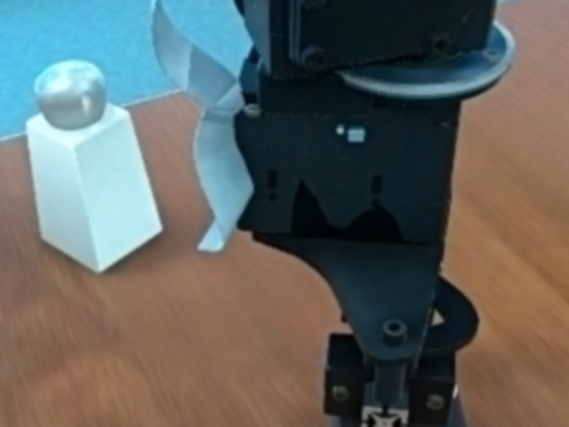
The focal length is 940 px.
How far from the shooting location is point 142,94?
1.881 meters

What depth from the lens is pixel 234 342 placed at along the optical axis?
1.054ft

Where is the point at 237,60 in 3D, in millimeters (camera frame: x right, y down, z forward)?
(-98, -313, 1971)

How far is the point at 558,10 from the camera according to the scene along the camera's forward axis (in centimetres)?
50.8

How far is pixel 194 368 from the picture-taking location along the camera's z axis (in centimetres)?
31.2

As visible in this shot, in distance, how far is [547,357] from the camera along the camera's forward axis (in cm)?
31.0

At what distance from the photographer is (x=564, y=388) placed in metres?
0.299

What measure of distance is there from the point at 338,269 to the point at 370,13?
6.3 centimetres

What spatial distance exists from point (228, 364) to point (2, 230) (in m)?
0.126

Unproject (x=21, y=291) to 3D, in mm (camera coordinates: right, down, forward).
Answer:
(-99, 29, 347)

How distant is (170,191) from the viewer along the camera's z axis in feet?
1.299

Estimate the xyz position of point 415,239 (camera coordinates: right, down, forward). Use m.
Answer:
(0.030, 0.006, 0.220)

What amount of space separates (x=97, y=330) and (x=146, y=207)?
5.7cm

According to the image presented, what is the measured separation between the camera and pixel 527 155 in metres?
0.404

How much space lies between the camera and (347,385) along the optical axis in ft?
0.693
